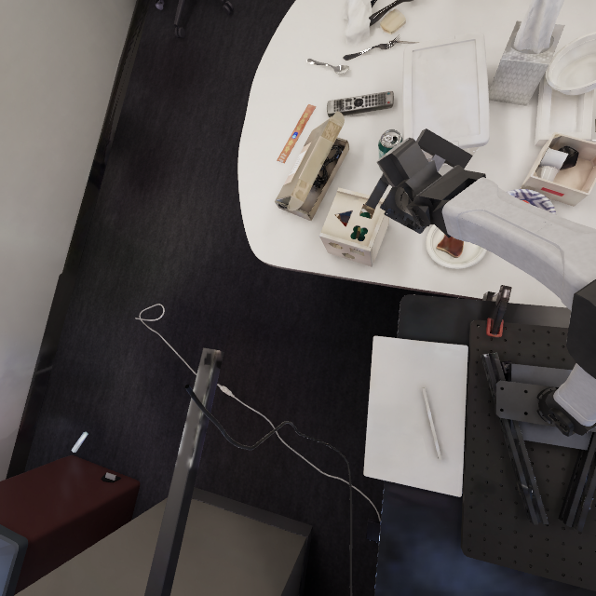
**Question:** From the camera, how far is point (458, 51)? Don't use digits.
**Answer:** Eight hundred forty millimetres

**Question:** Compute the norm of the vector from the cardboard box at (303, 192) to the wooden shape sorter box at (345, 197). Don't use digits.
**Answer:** One hundred twenty-two millimetres

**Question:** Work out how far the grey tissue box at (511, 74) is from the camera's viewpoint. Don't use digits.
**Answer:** Eight hundred nineteen millimetres

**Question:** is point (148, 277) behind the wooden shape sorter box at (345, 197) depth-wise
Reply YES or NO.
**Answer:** YES

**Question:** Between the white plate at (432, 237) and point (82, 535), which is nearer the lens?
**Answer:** The white plate at (432, 237)

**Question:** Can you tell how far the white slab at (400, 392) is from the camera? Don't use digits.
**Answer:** Six hundred ninety millimetres

